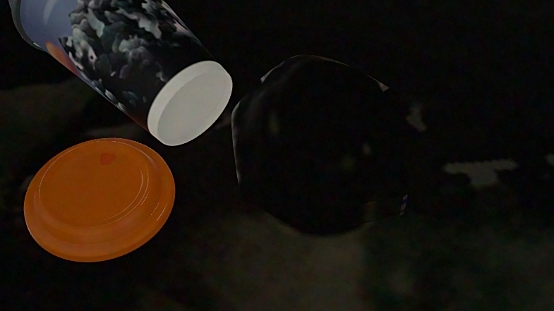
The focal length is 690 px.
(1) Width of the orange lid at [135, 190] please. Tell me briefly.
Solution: The breadth of the orange lid at [135, 190] is about 8.9 cm.
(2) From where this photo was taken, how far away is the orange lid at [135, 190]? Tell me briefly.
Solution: The distance between the lens and the orange lid at [135, 190] is 41.5 cm.
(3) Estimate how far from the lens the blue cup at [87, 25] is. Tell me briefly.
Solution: The distance from the camera to the blue cup at [87, 25] is 42.4 cm.
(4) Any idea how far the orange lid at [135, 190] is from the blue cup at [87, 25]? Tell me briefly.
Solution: From the orange lid at [135, 190] to the blue cup at [87, 25] it is 10.7 cm.
